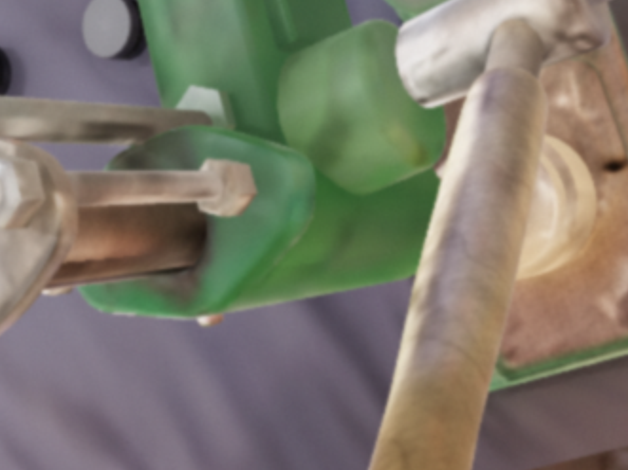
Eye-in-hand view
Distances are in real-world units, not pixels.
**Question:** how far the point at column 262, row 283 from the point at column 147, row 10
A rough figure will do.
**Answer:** 9cm.

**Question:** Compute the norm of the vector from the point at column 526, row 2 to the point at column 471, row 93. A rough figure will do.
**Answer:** 4cm.

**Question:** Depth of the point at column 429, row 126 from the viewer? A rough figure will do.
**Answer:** 29cm.

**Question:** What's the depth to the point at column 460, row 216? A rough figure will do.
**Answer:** 20cm.

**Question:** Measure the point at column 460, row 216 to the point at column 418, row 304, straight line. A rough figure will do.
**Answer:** 2cm.

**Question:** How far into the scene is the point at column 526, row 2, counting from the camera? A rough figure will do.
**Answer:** 26cm.

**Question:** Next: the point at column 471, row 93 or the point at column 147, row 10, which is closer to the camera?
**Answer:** The point at column 471, row 93.

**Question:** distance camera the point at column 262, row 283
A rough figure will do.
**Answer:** 27cm.

